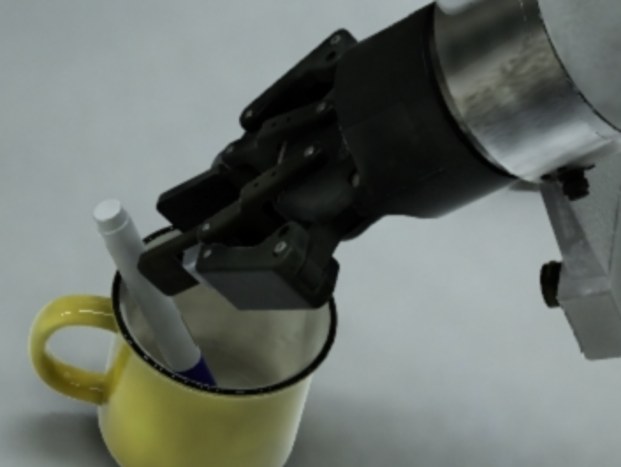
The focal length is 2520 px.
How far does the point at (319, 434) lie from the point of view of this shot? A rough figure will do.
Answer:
114 cm.
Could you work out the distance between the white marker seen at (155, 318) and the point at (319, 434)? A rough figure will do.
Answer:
11 cm.
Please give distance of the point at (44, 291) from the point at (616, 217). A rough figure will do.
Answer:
32 cm.
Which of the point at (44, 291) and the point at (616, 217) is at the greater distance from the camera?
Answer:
The point at (44, 291).
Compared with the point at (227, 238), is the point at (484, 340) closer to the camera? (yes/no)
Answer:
No.
